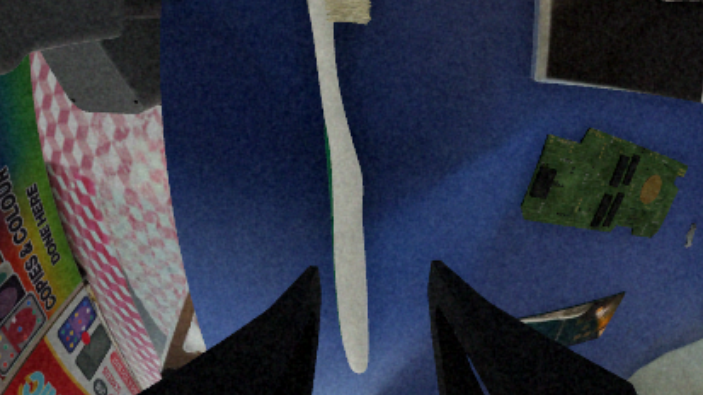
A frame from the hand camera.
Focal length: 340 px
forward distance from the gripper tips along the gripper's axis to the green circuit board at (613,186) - 1.9 cm
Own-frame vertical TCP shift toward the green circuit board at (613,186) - Up
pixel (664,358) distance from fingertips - 29.5 cm
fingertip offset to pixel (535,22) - Right 5.2 cm, up 8.3 cm, forward 2.2 cm
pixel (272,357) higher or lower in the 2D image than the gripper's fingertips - Lower
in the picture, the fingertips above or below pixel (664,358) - Above
